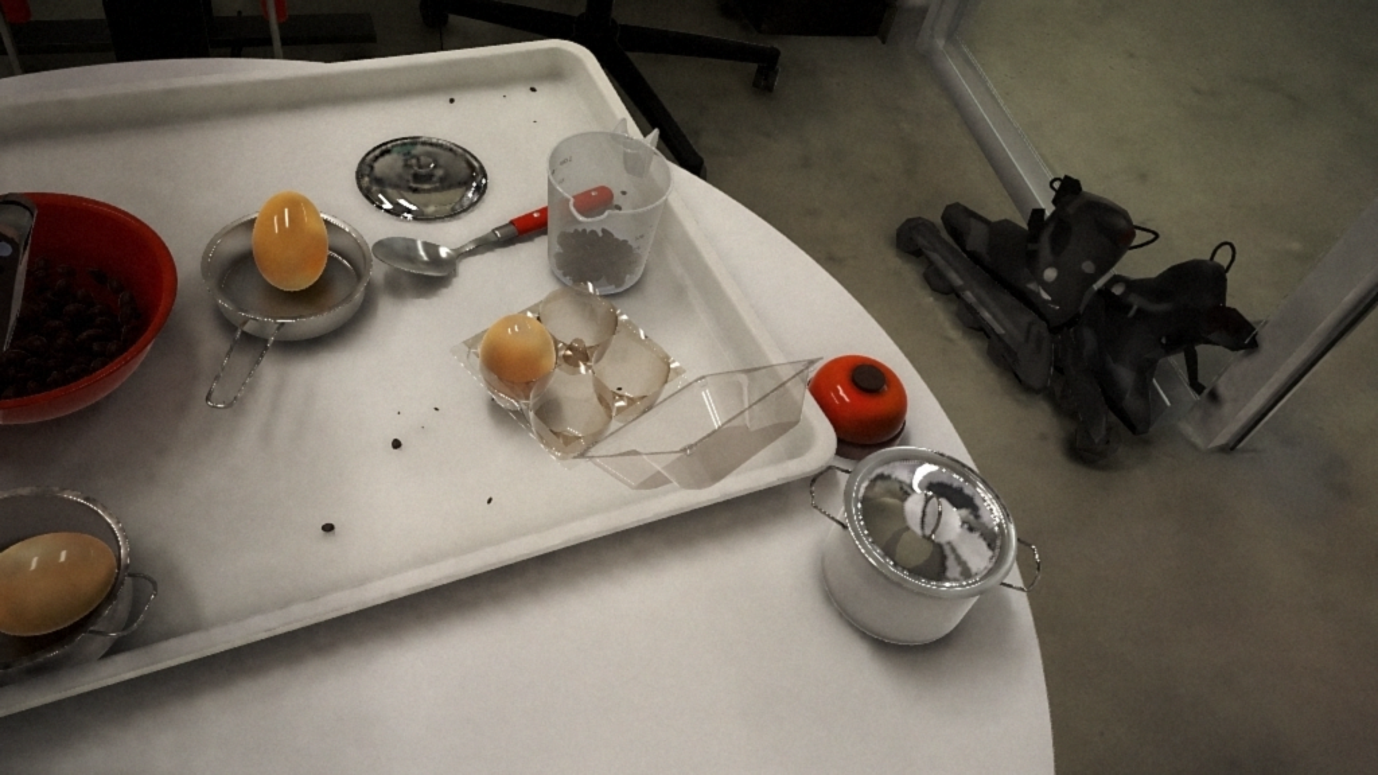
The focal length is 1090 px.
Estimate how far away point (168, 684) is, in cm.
53.4
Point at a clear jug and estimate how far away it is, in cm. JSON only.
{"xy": [629, 176], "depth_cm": 75.1}
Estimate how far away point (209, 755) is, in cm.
51.7
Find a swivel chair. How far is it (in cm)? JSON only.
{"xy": [607, 35], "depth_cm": 197.0}
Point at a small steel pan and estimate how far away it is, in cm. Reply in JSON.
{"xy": [263, 303], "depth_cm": 68.8}
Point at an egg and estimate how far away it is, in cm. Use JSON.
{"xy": [280, 226], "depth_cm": 67.1}
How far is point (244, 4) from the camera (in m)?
2.073
